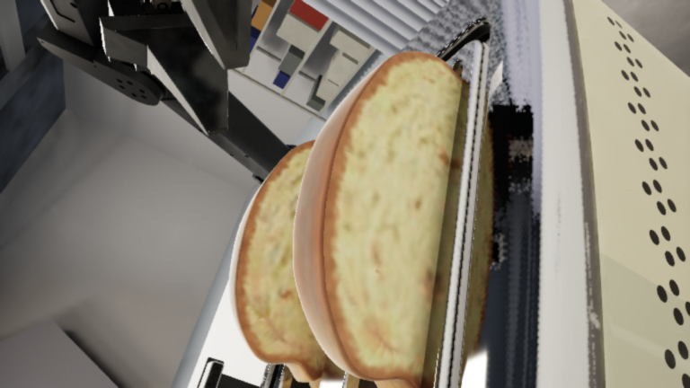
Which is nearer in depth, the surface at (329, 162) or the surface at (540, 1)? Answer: The surface at (329, 162)
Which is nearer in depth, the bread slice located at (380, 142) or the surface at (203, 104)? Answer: The bread slice located at (380, 142)
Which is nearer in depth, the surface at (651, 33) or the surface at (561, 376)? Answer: The surface at (561, 376)
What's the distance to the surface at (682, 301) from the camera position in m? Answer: About 0.091 m
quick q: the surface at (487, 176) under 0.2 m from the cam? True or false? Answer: True
